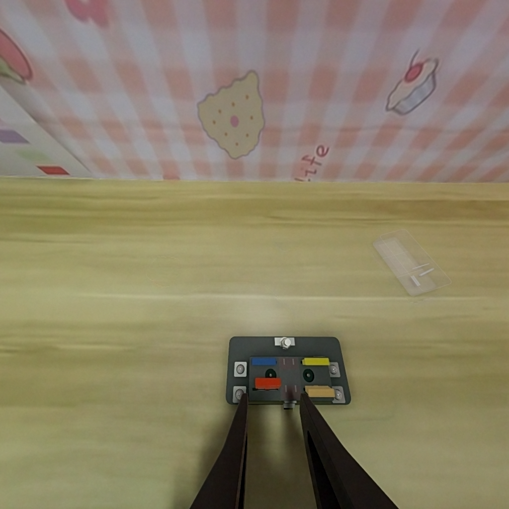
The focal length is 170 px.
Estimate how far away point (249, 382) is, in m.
0.13
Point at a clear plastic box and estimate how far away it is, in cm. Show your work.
Pixel: (418, 262)
Edges: (396, 276), (425, 251)
Span in pixels = √((425 - 396)² + (276 - 251)²) = 38 px
Physical span ≈ 4.3 cm
Depth = focal length · physical span / span in pixels = 170 · 4.3 / 38 = 19.2 cm
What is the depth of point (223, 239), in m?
0.22
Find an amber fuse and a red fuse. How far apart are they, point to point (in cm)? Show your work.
Amber fuse: pixel (314, 392), depth ≈ 11.8 cm
Red fuse: pixel (272, 383), depth ≈ 12.1 cm
Gap across the image ≈ 2.9 cm
Depth gap = 12.1 - 11.8 = 0.3 cm
Straight-line distance = √(gap across the image² + depth gap²) = √(2.9² + 0.3²) = 2.9 cm
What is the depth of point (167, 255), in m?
0.20
